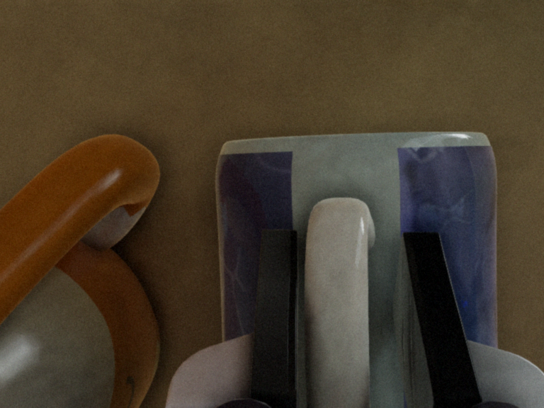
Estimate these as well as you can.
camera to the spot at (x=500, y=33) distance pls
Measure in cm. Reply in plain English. The spot at (x=500, y=33) has a depth from the camera of 19.0 centimeters.
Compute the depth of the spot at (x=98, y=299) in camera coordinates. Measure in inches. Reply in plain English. The estimated depth of the spot at (x=98, y=299) from the camera is 6.7 inches.
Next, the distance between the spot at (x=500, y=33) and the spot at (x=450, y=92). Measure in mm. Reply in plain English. The estimated distance from the spot at (x=450, y=92) to the spot at (x=500, y=33) is 26 millimeters.
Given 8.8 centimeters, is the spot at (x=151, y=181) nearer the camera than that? No.
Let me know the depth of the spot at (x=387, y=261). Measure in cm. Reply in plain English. The spot at (x=387, y=261) has a depth from the camera of 12.3 centimeters.
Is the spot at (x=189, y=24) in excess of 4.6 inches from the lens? Yes.
